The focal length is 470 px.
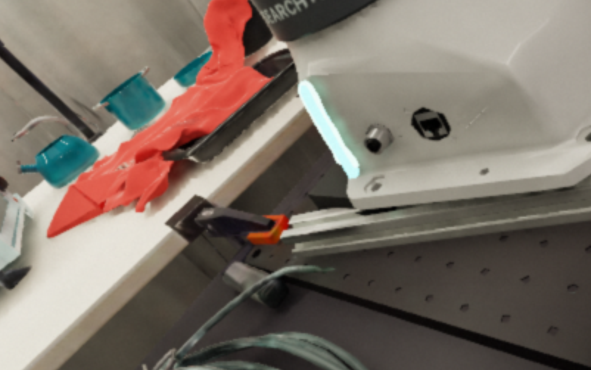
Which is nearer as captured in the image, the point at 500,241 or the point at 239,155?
the point at 500,241

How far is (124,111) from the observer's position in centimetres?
110.6

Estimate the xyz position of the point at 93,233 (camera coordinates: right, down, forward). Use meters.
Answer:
(-0.278, 0.073, 0.725)

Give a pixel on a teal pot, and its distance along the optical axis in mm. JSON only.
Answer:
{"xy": [128, 105], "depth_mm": 1099}

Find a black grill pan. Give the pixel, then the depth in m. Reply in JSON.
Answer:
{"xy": [223, 136], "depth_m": 0.658}

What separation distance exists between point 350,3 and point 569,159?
13.6 cm

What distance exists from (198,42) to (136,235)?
3.565 ft

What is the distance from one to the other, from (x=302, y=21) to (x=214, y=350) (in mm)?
223

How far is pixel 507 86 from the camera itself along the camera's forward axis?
21.5cm

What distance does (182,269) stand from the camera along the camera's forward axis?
1.66 meters

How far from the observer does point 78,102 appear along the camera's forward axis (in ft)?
4.78

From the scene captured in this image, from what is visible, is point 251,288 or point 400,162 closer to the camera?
point 400,162

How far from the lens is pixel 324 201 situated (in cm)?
35.7

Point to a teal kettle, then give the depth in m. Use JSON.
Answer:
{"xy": [62, 156], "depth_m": 1.094}

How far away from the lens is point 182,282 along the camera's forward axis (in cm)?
168.1

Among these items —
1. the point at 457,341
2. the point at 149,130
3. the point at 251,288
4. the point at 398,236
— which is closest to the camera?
the point at 457,341

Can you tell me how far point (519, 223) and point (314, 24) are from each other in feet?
0.53

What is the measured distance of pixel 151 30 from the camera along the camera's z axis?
150.0cm

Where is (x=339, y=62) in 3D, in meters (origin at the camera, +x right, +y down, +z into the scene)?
(0.027, -0.068, 0.269)

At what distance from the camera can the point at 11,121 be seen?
1.41 metres
